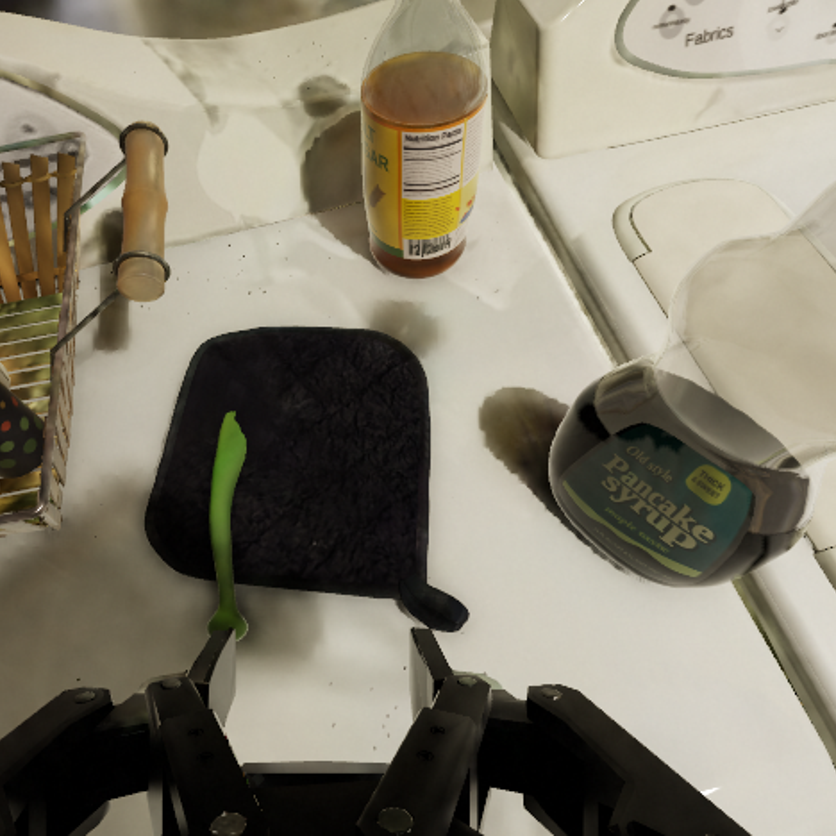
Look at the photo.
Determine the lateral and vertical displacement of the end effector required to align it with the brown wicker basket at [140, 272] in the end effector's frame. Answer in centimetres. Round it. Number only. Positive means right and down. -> (-7, -13)
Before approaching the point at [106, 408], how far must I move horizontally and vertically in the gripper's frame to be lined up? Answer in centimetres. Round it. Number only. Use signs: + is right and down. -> (-14, -8)
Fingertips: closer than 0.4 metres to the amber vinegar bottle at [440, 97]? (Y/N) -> Y
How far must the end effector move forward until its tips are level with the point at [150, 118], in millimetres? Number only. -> 209
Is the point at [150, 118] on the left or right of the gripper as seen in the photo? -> left
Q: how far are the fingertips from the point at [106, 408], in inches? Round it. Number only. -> 10
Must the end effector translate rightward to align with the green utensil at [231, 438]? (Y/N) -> N
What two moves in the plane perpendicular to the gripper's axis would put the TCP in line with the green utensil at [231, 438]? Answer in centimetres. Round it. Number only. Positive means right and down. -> (-5, -6)
